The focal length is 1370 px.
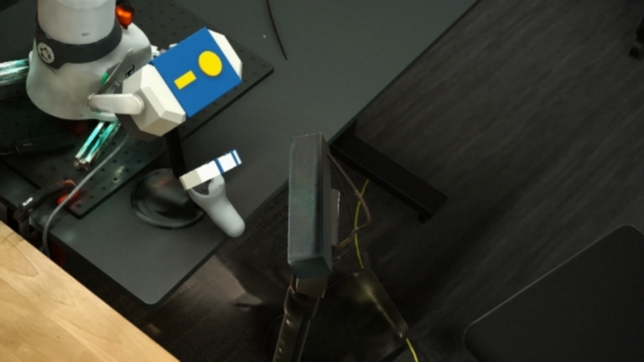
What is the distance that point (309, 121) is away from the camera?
219.3 centimetres

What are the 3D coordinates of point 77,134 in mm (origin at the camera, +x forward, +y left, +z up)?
(2078, 371, 71)

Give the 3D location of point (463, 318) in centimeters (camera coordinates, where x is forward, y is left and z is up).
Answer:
(293.1, -30.3, -29.4)

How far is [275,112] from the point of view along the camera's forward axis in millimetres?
2194

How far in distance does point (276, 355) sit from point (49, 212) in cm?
51.4

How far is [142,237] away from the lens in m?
1.977

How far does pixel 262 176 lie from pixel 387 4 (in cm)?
49.3

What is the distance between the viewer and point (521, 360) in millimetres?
2265

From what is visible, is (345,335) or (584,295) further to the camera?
(345,335)

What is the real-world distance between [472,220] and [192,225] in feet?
4.057

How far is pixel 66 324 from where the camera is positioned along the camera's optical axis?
1.867m

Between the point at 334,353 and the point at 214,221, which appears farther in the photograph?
the point at 334,353

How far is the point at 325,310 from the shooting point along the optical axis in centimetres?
280.5

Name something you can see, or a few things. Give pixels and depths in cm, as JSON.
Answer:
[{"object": "blue white block", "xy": [155, 94], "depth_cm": 188.2}, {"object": "hand controller", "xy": [206, 191], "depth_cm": 193.5}]

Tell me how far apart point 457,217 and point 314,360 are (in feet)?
1.919

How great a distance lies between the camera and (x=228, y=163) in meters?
1.914

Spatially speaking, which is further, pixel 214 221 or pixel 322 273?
pixel 214 221

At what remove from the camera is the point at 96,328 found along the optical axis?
6.137ft
